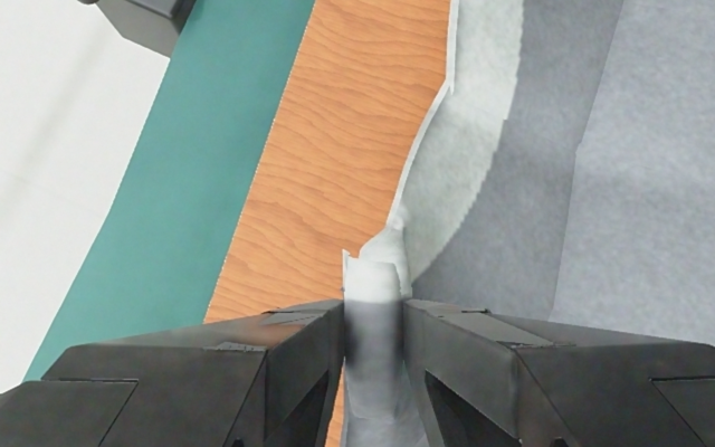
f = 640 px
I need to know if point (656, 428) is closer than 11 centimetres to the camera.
Yes
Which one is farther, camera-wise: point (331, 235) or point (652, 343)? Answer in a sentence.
Comparing point (652, 343) and point (331, 235), the more distant object is point (331, 235).
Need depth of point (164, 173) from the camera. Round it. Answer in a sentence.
The camera is separated from point (164, 173) by 32 centimetres.
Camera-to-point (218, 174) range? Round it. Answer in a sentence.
Point (218, 174) lies at roughly 32 centimetres from the camera.
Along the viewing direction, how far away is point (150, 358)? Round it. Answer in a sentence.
The distance from the camera to point (150, 358) is 7 centimetres.
